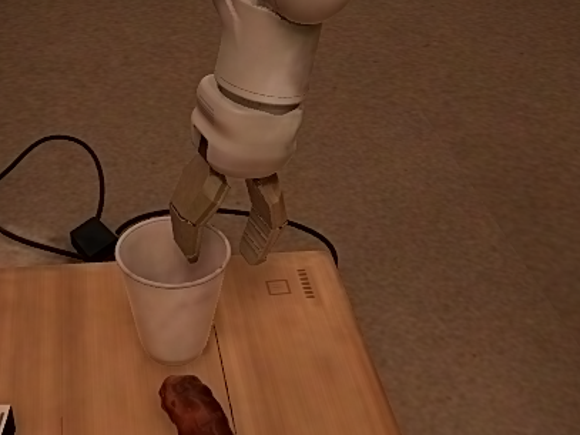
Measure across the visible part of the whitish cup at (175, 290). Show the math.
Real span ≈ 9.0 cm
Endpoints: (122, 276), (216, 302)
Apparent span = √((216 - 122)² + (302 - 276)²) = 98 px
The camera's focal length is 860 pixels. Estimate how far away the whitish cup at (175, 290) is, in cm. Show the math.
Depth = focal length × real span / apparent span = 860 × 9.0 / 98 = 79.0 cm
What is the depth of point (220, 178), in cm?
73.0
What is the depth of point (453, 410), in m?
1.409
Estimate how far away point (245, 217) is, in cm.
181.7
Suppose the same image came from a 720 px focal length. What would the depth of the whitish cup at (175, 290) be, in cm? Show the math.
Depth = focal length × real span / apparent span = 720 × 9.0 / 98 = 66.1 cm
